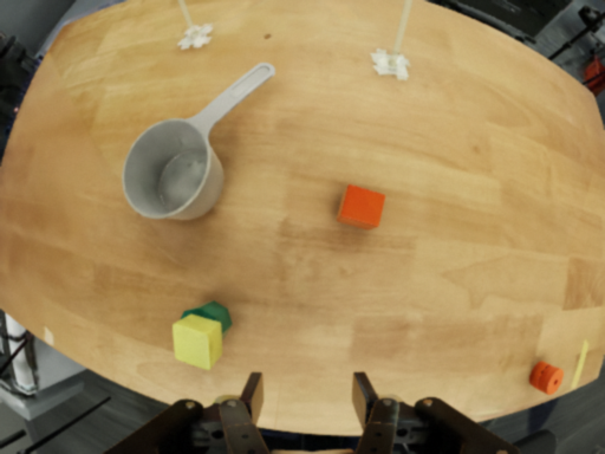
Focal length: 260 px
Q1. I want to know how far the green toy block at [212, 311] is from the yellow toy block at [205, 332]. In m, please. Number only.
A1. 0.043

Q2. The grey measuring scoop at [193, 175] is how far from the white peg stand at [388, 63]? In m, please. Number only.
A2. 0.252

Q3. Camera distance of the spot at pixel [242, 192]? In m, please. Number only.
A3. 0.246

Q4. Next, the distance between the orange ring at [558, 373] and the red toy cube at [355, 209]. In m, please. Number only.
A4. 0.342

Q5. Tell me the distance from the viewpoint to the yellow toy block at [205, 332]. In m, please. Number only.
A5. 0.164

